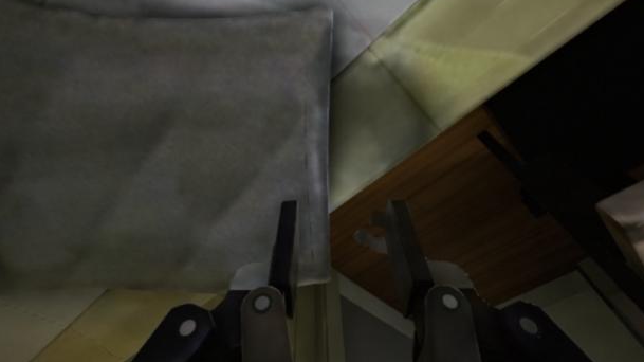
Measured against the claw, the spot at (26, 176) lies left.
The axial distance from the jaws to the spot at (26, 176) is 3.3 cm.
